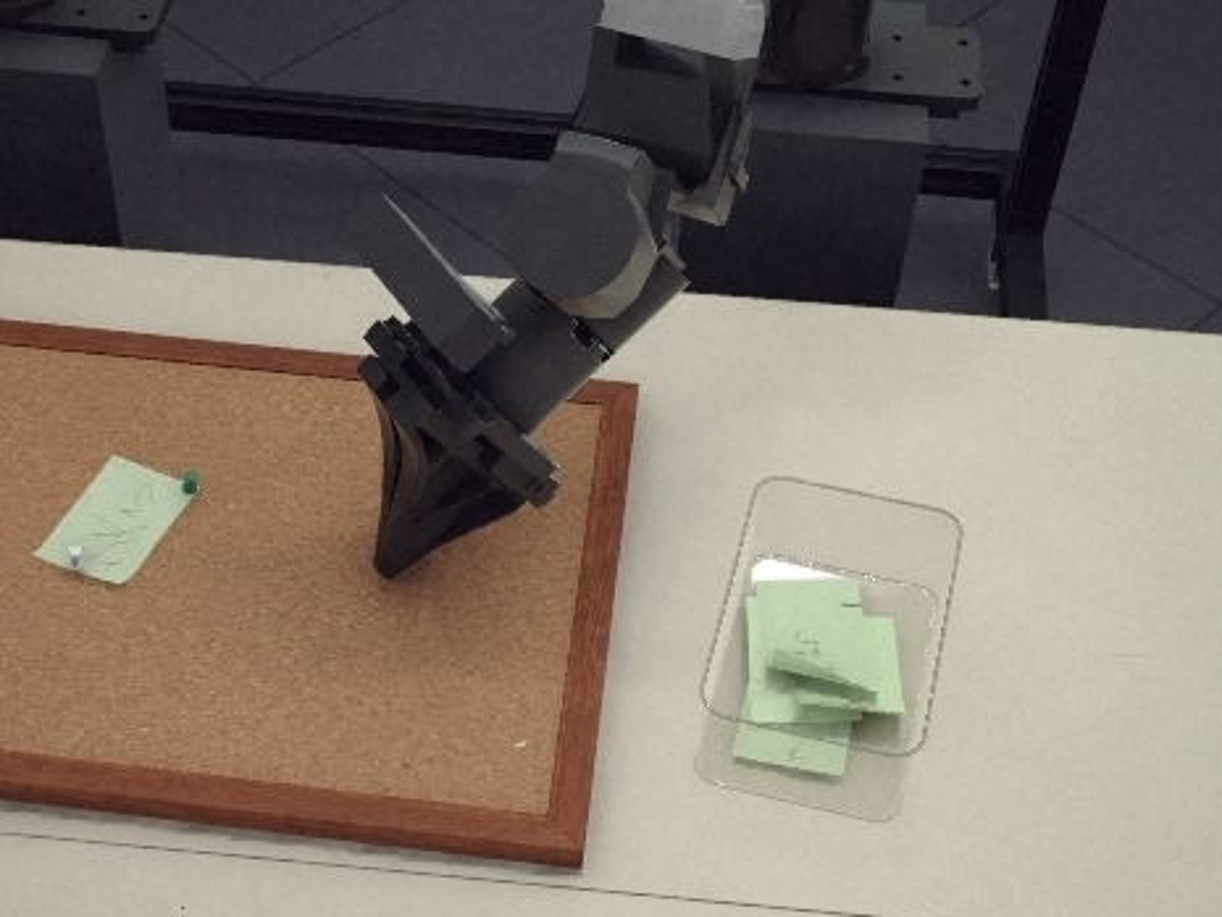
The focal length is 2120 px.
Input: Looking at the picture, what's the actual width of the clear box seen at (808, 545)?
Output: roughly 102 mm
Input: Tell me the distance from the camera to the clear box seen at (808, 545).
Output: Maybe 1055 mm.
